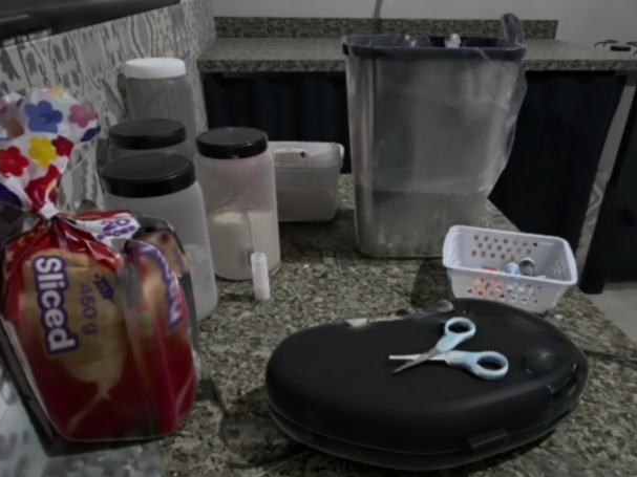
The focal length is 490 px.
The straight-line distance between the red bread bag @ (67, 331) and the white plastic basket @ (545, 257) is 54 centimetres.
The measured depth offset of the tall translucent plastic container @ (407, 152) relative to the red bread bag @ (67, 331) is 26 centimetres.
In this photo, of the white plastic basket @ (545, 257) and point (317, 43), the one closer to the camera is the white plastic basket @ (545, 257).
